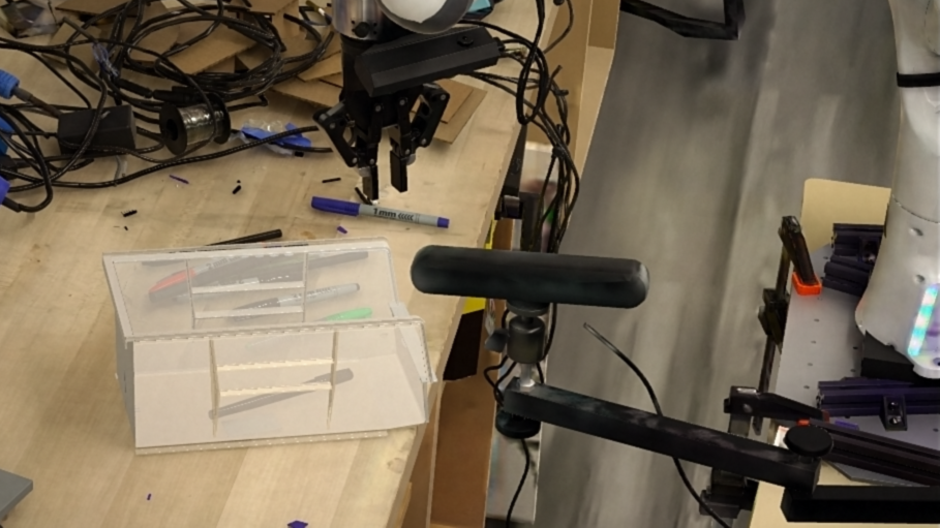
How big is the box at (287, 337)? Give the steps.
Actual size ≈ 27.0 cm
Edges: (115, 350), (424, 327)
Size in pixels = sqrt((424 - 115)^2 + (350 - 327)^2) = 310 px
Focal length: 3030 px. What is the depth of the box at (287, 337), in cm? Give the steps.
Distance = focal length * actual size / size in pixels = 3030 * 27.0 / 310 = 263.9 cm
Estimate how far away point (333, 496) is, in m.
2.59
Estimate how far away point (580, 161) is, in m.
4.81
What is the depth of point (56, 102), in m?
3.19
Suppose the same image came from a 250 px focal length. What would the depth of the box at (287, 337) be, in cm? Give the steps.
Distance = focal length * actual size / size in pixels = 250 * 27.0 / 310 = 21.8 cm
